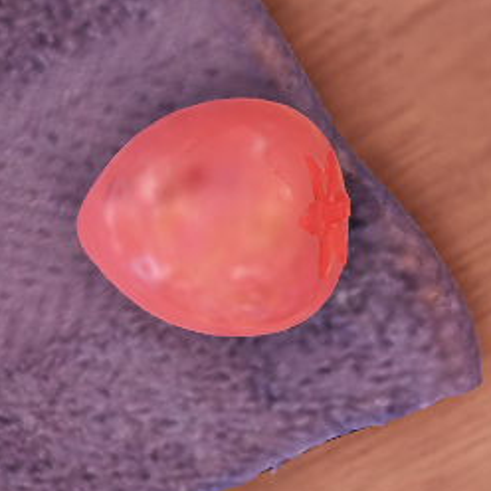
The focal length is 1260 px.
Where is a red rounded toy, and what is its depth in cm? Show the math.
Position in the image: (189, 191)
Edges: (140, 131), (318, 309)
Size in the image = sqrt((318 - 140)^2 + (309 - 131)^2) = 252 px
Actual size ≈ 4.0 cm
Depth = focal length * actual size / size in the image = 1260 * 4.0 / 252 = 20.0 cm
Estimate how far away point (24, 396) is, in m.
0.241
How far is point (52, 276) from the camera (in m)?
0.234
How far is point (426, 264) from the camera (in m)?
0.231
